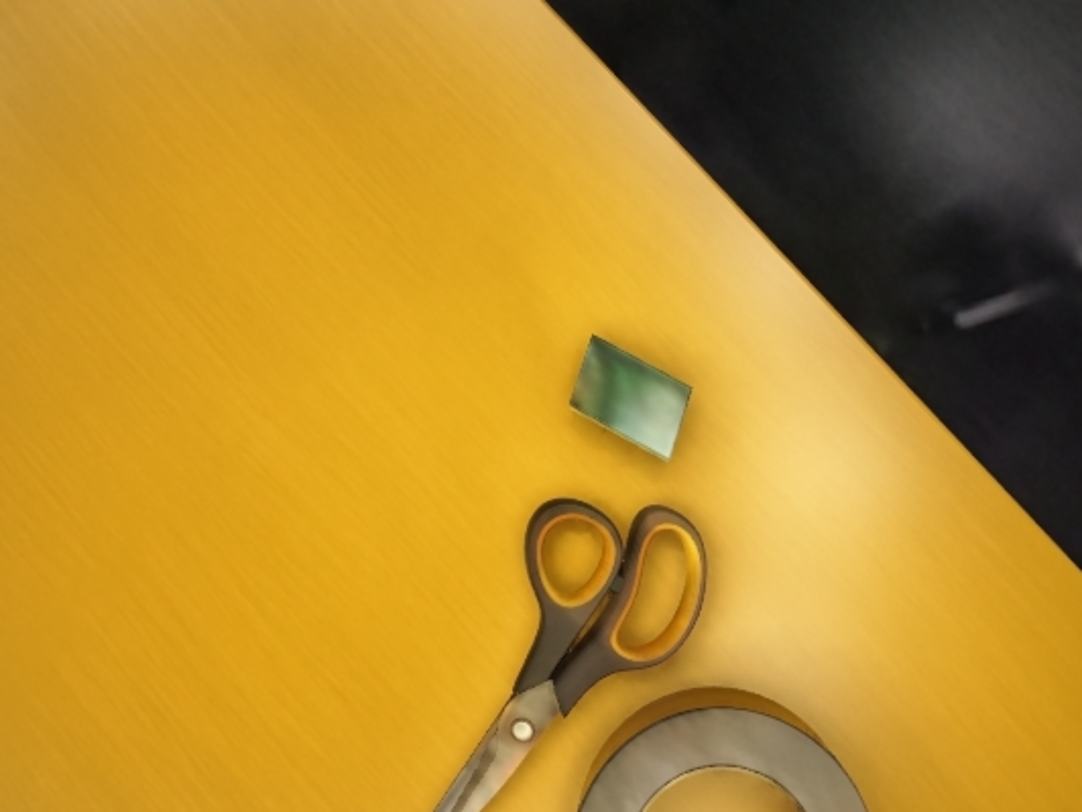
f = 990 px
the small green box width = 3.3 cm
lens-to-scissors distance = 43.4 cm
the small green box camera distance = 43.6 cm
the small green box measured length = 5.0 cm
